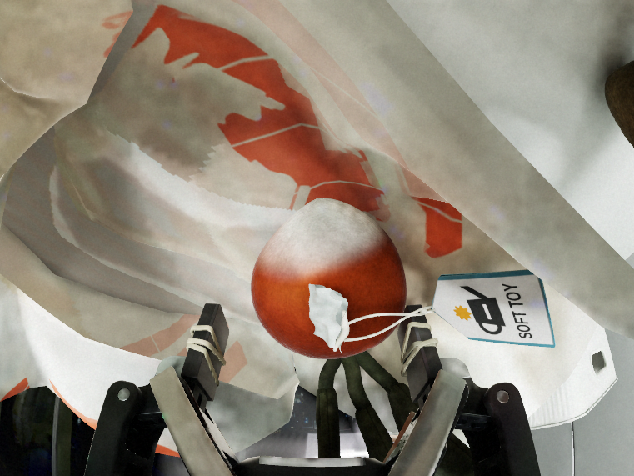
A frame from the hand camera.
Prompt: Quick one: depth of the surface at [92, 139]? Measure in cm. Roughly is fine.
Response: about 10cm

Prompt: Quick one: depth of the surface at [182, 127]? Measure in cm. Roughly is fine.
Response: about 10cm

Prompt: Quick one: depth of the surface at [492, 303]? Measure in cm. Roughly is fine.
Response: about 7cm

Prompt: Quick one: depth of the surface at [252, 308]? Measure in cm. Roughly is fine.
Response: about 25cm

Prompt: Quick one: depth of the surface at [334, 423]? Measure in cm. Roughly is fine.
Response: about 13cm

